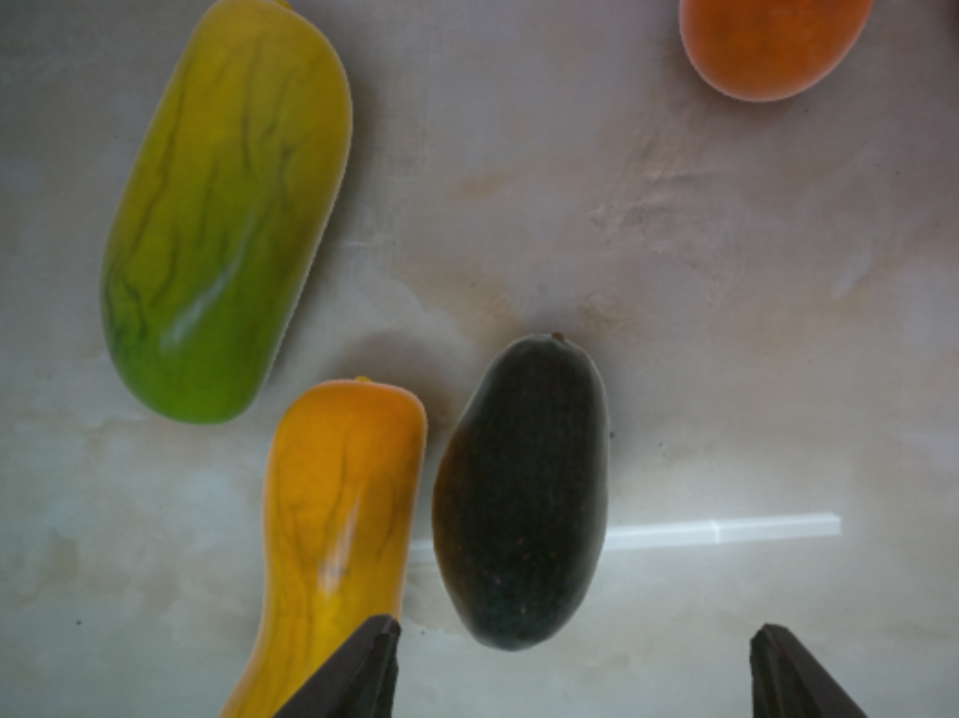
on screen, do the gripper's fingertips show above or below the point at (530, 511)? In the picture, the gripper's fingertips are below the point at (530, 511).
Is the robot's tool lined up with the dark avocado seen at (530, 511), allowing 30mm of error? Yes
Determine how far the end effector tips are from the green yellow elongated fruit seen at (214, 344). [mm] The green yellow elongated fruit seen at (214, 344) is 124mm away.
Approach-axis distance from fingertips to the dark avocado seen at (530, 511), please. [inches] Roughly 1.6in.
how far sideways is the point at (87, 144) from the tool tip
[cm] Just about 16.4cm left.
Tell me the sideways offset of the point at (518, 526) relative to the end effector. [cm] Close to 1.4cm left.
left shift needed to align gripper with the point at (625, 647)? No
